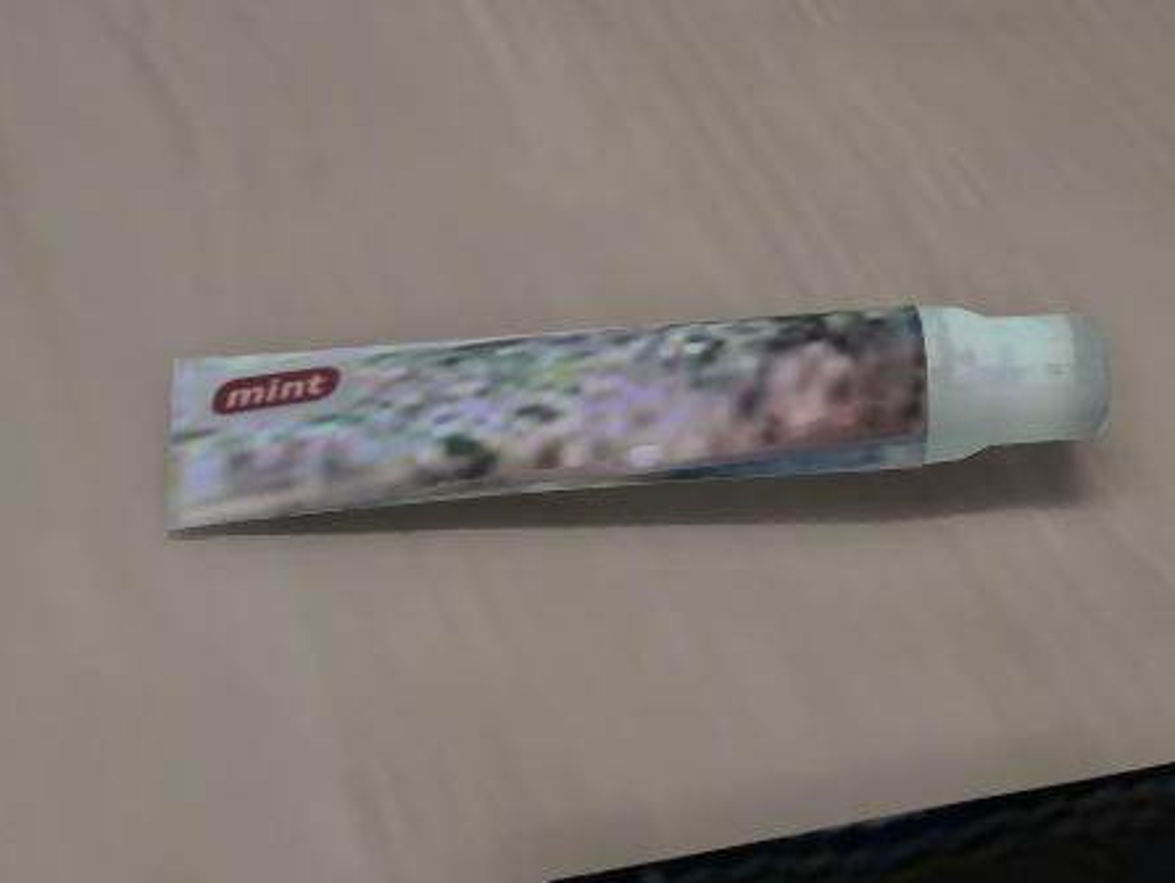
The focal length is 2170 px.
- Measure longest side of the floral toothpaste tube near (243, 438). Roughly is fine. Tell me briefly.
- About 15 cm.
- What is the depth value of the floral toothpaste tube near (243, 438)? Roughly is fine. Tell me briefly.
- It's about 44 cm away.
